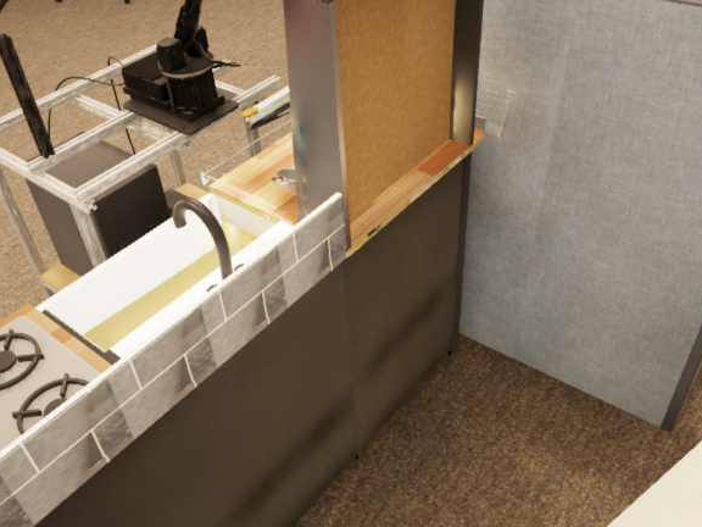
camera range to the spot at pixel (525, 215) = 1.28 meters
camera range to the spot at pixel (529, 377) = 1.45 meters
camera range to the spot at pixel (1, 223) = 1.96 meters
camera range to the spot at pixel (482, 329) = 1.51 meters
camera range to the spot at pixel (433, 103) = 1.09 meters
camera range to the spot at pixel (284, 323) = 0.93 meters
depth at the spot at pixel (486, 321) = 1.49 meters
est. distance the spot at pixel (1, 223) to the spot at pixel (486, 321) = 1.40 meters
